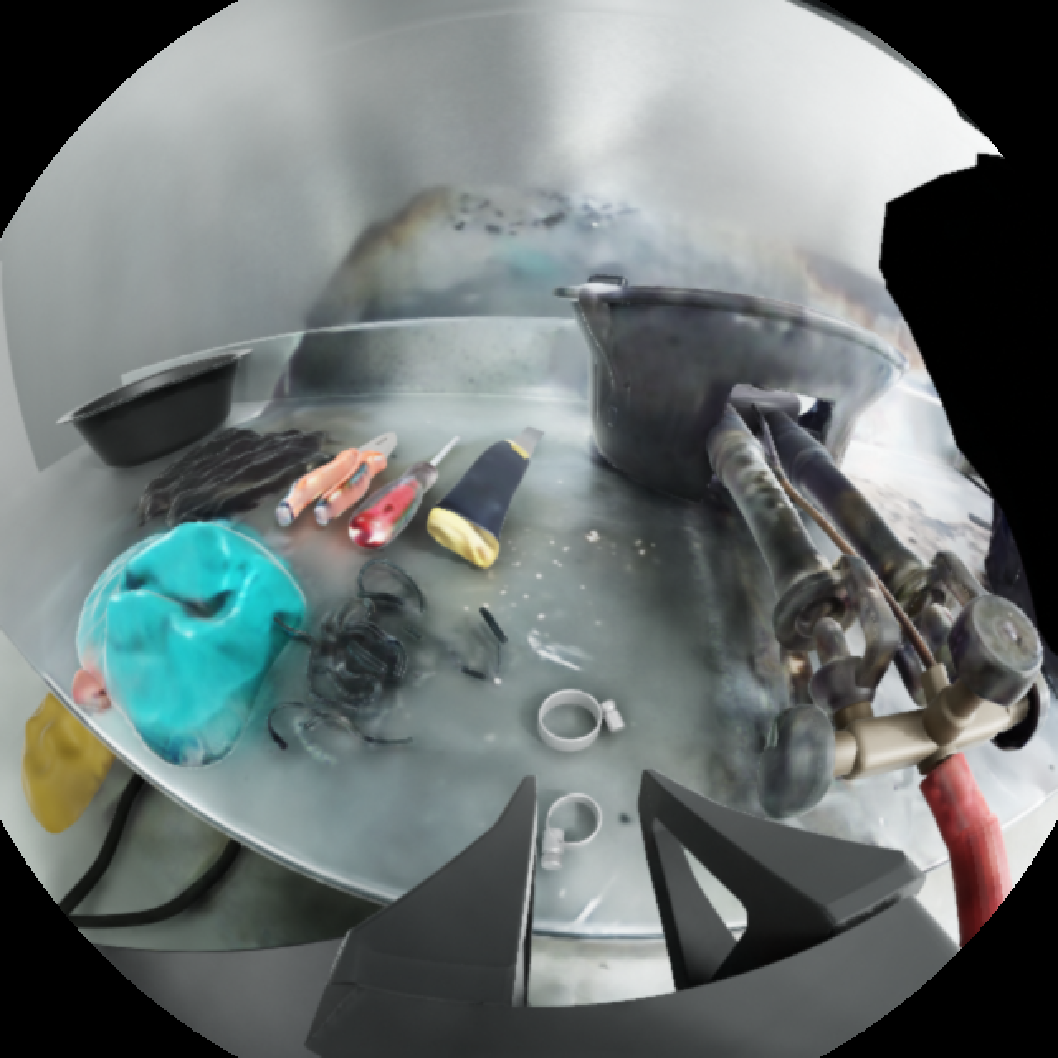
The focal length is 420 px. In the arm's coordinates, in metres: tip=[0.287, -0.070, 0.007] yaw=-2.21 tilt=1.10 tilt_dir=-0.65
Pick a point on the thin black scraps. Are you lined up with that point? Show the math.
Thin black scraps: pixel (369, 629)
Spot straight below the gripper: (573, 828)
Gap right in the picture ≈ -0.088 m
Gap up in the picture ≈ 0.079 m
Picture right, in the arm's axes = (cos(yaw), sin(yaw)) = (cos(-2.21), sin(-2.21)) = (-0.597, -0.803)
Picture up, in the arm's axes = (-sin(yaw), cos(yaw)) = (0.803, -0.597)
Move = gap right · picture right + gap up · picture up = -0.088 · (-0.597, -0.803) + 0.079 · (0.803, -0.597) = (0.116, 0.024) m
New position = tip + move = (0.287, -0.070) + (0.116, 0.024) = (0.403, -0.046) m
Distance to move = √(0.116² + 0.024²) = 0.118 m
Lined up (within 0.02 m)? 0.118 ≥ 0.02, so no
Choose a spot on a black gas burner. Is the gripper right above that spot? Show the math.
Black gas burner: pixel (663, 405)
Spot straight below the gripper: (573, 828)
Gap right in the picture ≈ 0.083 m
Gap up in the picture ≈ 0.251 m
Picture right, in the arm's axes = (cos(yaw), sin(yaw)) = (cos(-2.21), sin(-2.21)) = (-0.597, -0.803)
Picture up, in the arm's axes = (-sin(yaw), cos(yaw)) = (0.803, -0.597)
Move = gap right · picture right + gap up · picture up = 0.083 · (-0.597, -0.803) + 0.251 · (0.803, -0.597) = (0.152, -0.216) m
New position = tip + move = (0.287, -0.070) + (0.152, -0.216) = (0.439, -0.286) m
Distance to move = √(0.152² + (-0.216)²) = 0.264 m
Lined up (within 0.02 m)? 0.264 ≥ 0.02, so no
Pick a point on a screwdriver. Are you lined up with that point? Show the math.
Screwdriver: pixel (390, 501)
Spot straight below the gripper: (573, 828)
Gap right in the picture ≈ -0.101 m
Gap up in the picture ≈ 0.175 m
Picture right, in the arm's axes = (cos(yaw), sin(yaw)) = (cos(-2.21), sin(-2.21)) = (-0.597, -0.803)
Picture up, in the arm's axes = (-sin(yaw), cos(yaw)) = (0.803, -0.597)
Move = gap right · picture right + gap up · picture up = -0.101 · (-0.597, -0.803) + 0.175 · (0.803, -0.597) = (0.201, -0.023) m
New position = tip + move = (0.287, -0.070) + (0.201, -0.023) = (0.488, -0.093) m
Distance to move = √(0.201² + (-0.023)²) = 0.202 m
Lined up (within 0.02 m)? 0.202 ≥ 0.02, so no
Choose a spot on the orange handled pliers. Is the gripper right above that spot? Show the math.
Orange handled pliers: pixel (357, 465)
Spot straight below the gripper: (573, 828)
Gap right in the picture ≈ -0.154 m
Gap up in the picture ≈ 0.248 m
Picture right, in the arm's axes = (cos(yaw), sin(yaw)) = (cos(-2.21), sin(-2.21)) = (-0.597, -0.803)
Picture up, in the arm's axes = (-sin(yaw), cos(yaw)) = (0.803, -0.597)
Move = gap right · picture right + gap up · picture up = -0.154 · (-0.597, -0.803) + 0.248 · (0.803, -0.597) = (0.291, -0.024) m
New position = tip + move = (0.287, -0.070) + (0.291, -0.024) = (0.578, -0.094) m
Distance to move = √(0.291² + (-0.024)²) = 0.292 m
Lined up (within 0.02 m)? 0.292 ≥ 0.02, so no
